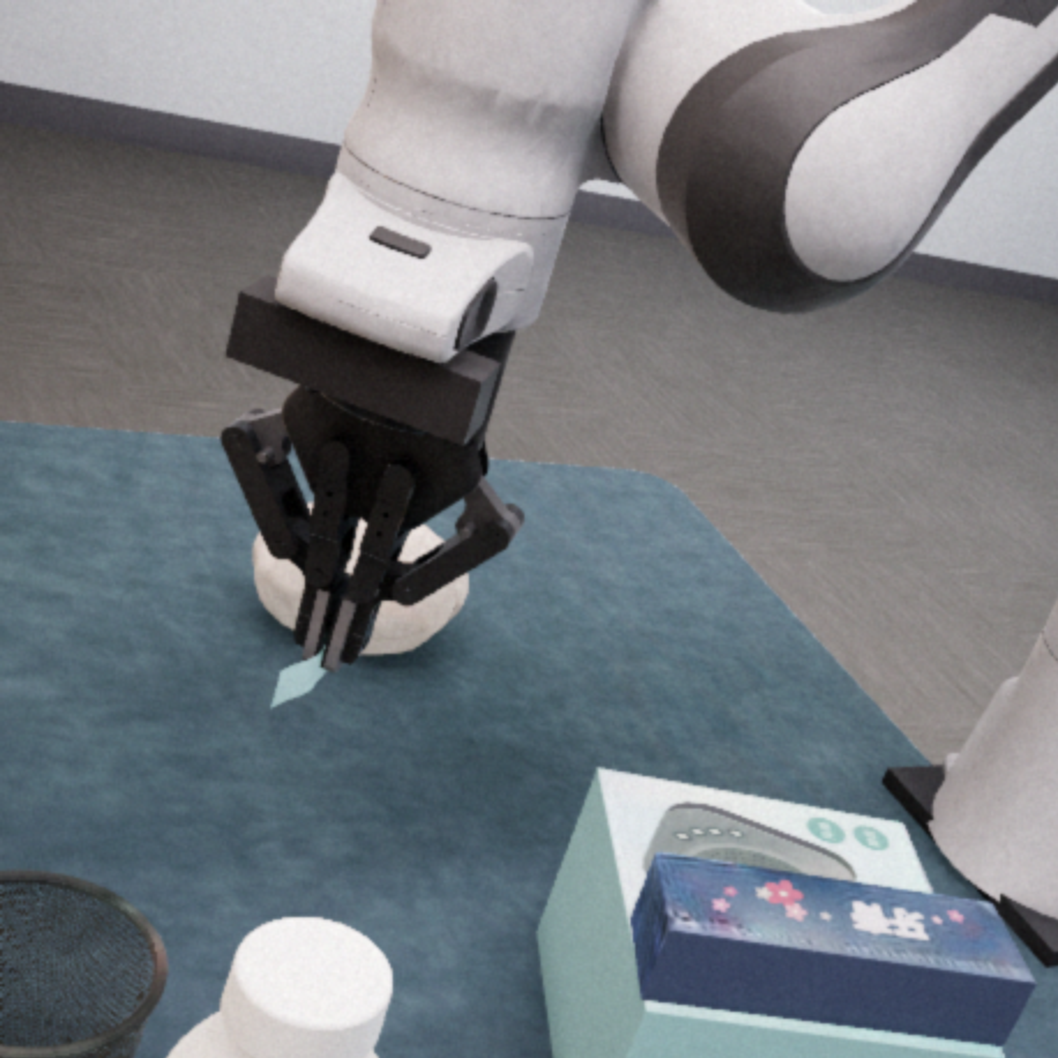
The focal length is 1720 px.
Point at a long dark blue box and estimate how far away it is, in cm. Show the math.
Location: (874, 934)
Edges: (631, 923), (1032, 975)
Size in the image = sqrt((1032 - 631)^2 + (975 - 923)^2) = 404 px
Real size ≈ 16.8 cm
Distance from the camera = focal length * real size / size in the image = 1720 * 16.8 / 404 = 71.5 cm
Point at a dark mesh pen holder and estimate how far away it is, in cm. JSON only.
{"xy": [84, 1049], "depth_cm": 56.1}
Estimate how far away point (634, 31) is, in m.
0.632
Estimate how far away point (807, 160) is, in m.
0.568
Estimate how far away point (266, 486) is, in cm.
69.8
